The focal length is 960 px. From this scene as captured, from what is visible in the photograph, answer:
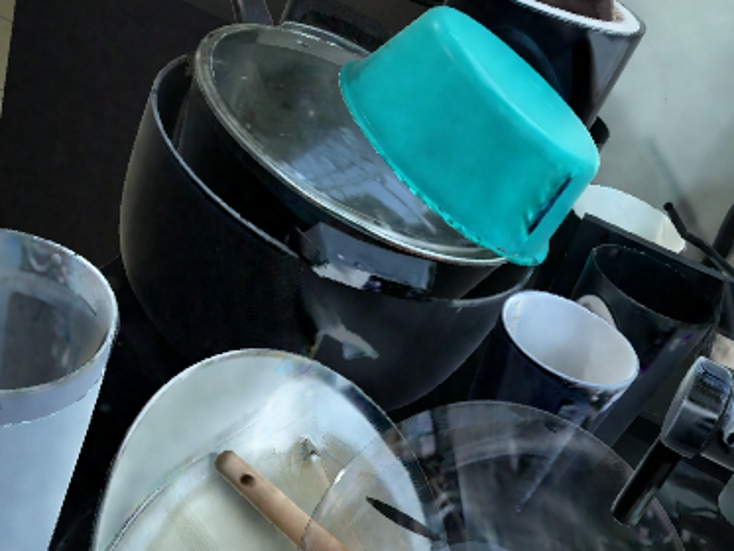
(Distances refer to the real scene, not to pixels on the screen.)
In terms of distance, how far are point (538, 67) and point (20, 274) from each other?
397mm

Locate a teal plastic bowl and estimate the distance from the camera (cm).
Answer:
(457, 87), 51.8 cm

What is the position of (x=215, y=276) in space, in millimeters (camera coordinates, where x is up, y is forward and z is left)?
(0, 502, 79)

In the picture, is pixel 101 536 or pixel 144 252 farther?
pixel 144 252

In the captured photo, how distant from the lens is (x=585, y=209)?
28.18 inches

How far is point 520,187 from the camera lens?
0.532m

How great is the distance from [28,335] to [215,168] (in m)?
0.171

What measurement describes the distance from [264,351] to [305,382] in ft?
0.131

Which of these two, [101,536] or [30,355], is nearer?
[30,355]

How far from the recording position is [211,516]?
49.5 cm

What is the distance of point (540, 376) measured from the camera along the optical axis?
50.5 cm

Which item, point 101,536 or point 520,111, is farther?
point 520,111

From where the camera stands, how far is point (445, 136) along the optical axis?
1.711 ft

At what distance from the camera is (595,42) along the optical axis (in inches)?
25.21

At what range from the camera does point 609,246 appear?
0.602 m

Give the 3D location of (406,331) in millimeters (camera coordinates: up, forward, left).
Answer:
(-29, 511, -21)

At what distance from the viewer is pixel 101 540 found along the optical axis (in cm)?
42.2

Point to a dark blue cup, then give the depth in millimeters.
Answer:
(573, 363), 575 millimeters

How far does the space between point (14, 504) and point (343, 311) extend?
20.1cm
